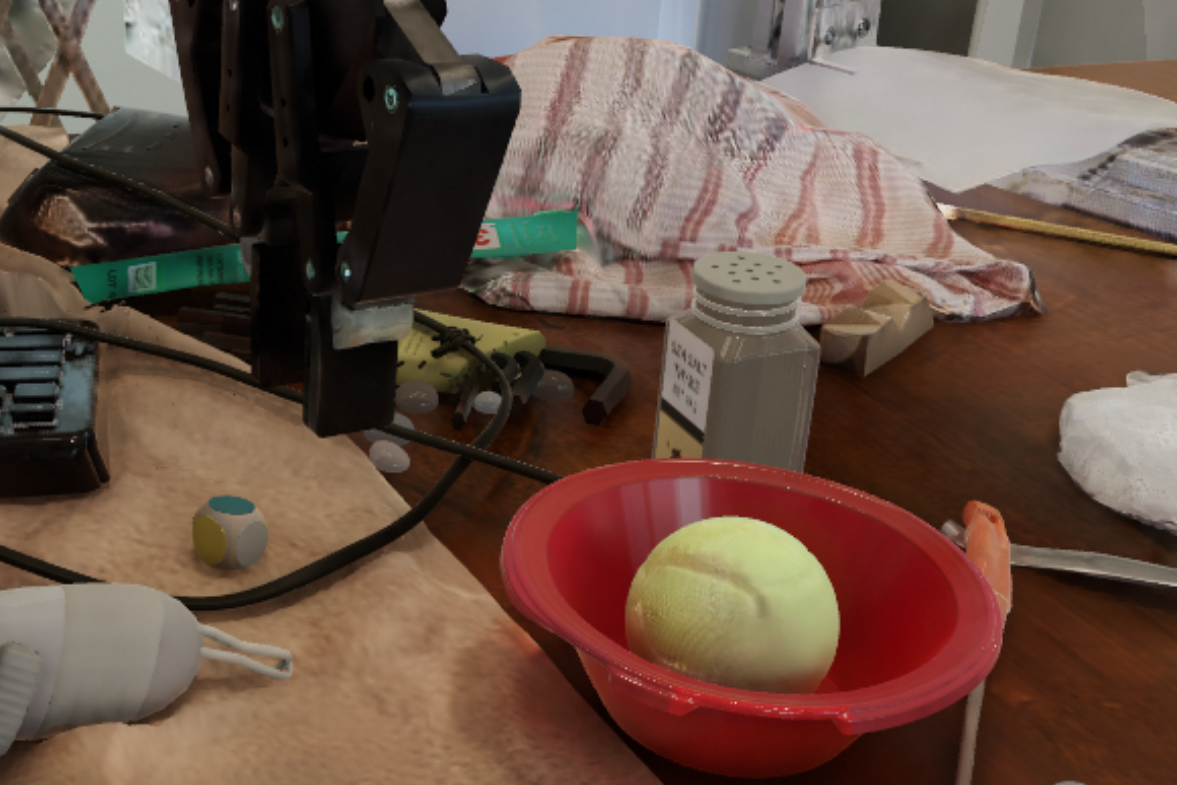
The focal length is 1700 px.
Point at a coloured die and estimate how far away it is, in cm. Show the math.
Position in the image: (240, 532)
Endpoints: (193, 532), (267, 532)
Apparent size = 267 - 193 = 74 px
Actual size ≈ 2.4 cm
Depth = focal length × actual size / apparent size = 1700 × 2.4 / 74 = 55.1 cm
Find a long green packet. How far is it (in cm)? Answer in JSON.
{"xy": [212, 260], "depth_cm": 78.0}
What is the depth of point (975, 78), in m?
1.095
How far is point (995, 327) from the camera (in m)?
0.826
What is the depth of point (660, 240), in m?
0.851
